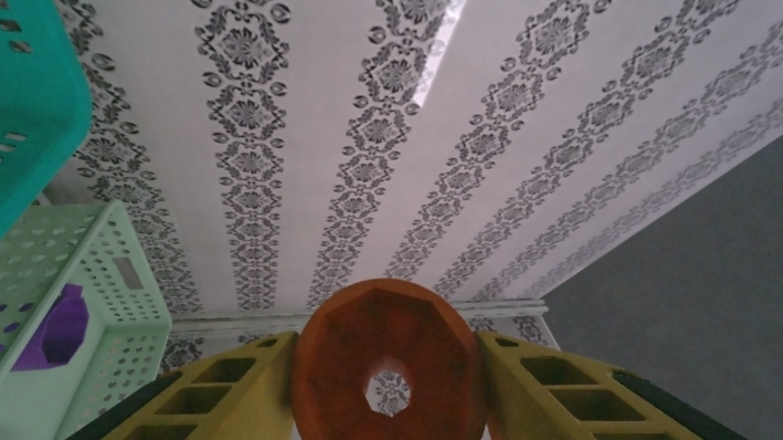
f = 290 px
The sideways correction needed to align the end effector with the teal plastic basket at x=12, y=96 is 8.8 in left.
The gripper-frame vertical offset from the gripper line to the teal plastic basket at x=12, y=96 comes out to 3.0 in up.
